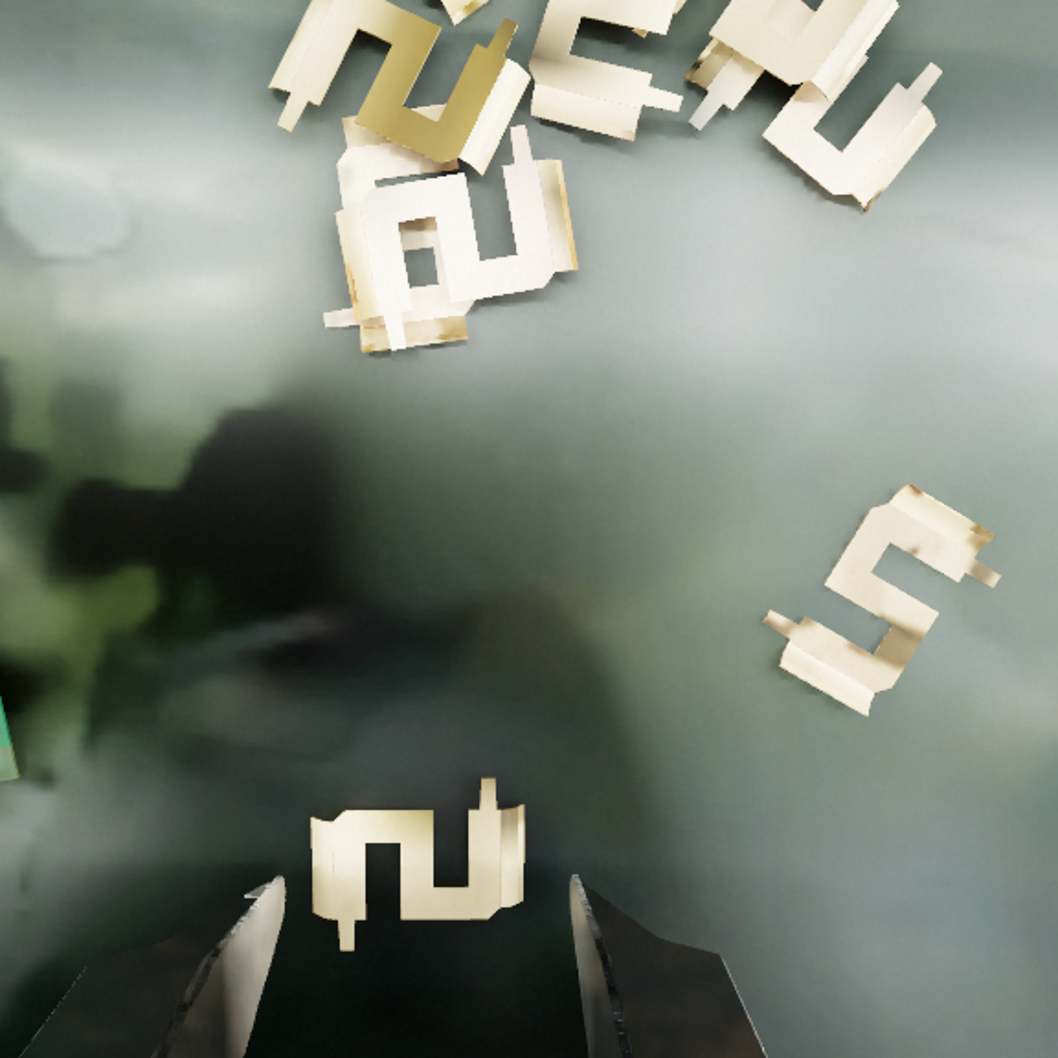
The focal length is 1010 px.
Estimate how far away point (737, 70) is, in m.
0.125
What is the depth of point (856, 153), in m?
0.126
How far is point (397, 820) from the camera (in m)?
0.135
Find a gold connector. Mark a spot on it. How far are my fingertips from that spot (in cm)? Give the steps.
Where the fingertips would meet: at (427, 895), depth ≈ 13.2 cm
Gold connector: at (493, 851), depth ≈ 13.5 cm
Forward = object depth - fingertip depth = 13.5 - 13.2 = 0.3 cm
Right of the fingertips ≈ 0.9 cm
Down from the fingertips ≈ -0.5 cm
Total distance = √(forward² + right² + down²) = √(0.3² + 0.9² + (-0.5)²) = 1.1 cm
